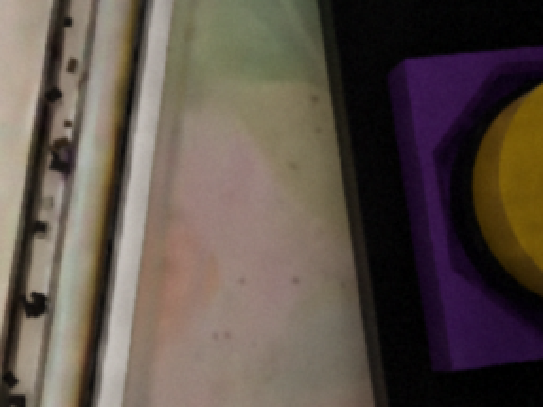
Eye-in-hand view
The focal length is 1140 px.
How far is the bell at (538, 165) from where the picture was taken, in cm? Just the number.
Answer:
21.6
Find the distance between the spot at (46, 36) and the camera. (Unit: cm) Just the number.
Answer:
26.0
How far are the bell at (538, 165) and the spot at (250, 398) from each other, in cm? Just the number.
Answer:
8.3
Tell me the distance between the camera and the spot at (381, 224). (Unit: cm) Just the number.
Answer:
24.9
